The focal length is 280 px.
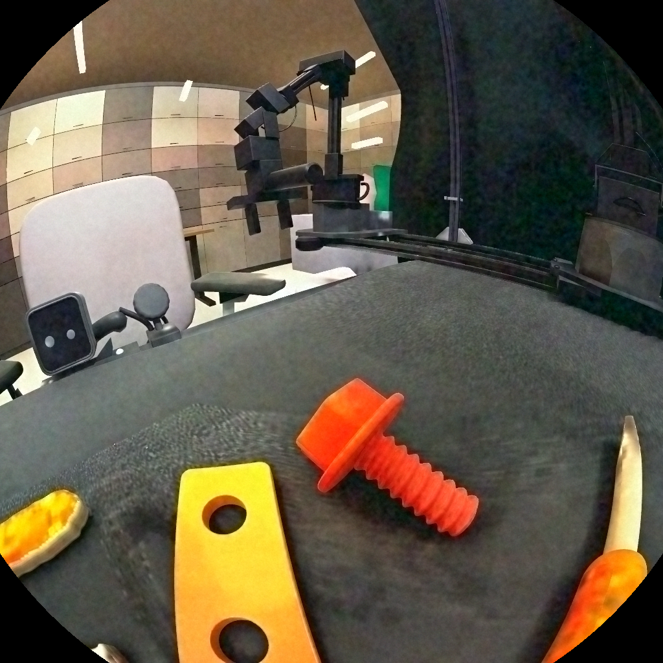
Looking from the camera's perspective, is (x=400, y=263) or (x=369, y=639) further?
(x=400, y=263)

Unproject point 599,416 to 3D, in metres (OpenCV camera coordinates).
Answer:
(0.130, 0.041, 0.083)

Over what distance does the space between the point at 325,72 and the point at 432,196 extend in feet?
1.135

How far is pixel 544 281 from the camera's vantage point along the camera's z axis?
275 mm

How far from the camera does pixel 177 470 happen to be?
0.077 meters

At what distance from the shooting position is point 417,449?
0.286 feet

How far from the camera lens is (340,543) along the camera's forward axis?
0.190 feet

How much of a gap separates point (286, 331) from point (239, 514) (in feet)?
0.401

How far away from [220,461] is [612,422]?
17.5 cm

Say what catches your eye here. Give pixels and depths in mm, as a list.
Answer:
- flat strip (258, 562): 47 mm

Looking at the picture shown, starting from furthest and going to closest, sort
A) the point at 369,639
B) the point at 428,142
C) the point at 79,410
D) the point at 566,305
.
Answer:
1. the point at 428,142
2. the point at 566,305
3. the point at 79,410
4. the point at 369,639

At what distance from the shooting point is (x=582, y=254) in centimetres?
22.7

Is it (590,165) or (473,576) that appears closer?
(473,576)

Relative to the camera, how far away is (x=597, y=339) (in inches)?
5.94

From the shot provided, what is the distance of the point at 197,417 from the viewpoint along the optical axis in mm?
102

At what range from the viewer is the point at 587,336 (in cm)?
15.7

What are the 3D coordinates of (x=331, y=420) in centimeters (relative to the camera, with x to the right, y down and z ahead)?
(0.0, 2.1, 6.3)

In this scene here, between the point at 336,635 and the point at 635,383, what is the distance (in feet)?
0.681
